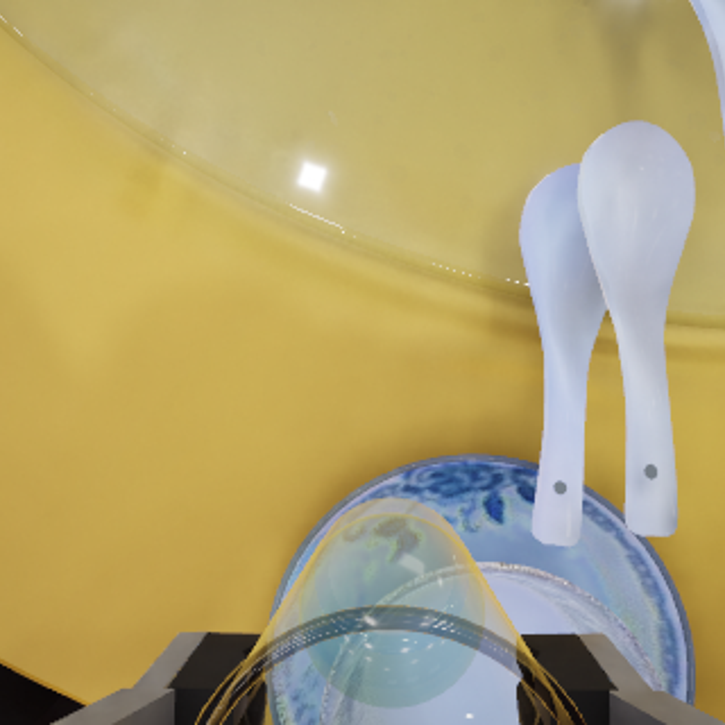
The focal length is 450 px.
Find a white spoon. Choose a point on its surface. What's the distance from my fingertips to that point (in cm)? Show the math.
Where the fingertips would meet: at (391, 667), depth ≈ 8.2 cm
White spoon: at (637, 173), depth ≈ 15.5 cm
Forward = object depth − fingertip depth = 15.5 − 8.2 = 7.3 cm
Right of the fingertips ≈ 8.5 cm
Down from the fingertips ≈ -12.0 cm
Total distance = √(forward² + right² + down²) = √(7.3² + 8.5² + (-12.0)²) = 16.4 cm
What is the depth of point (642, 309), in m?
0.15
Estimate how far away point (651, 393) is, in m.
0.14
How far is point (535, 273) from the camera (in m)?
0.16
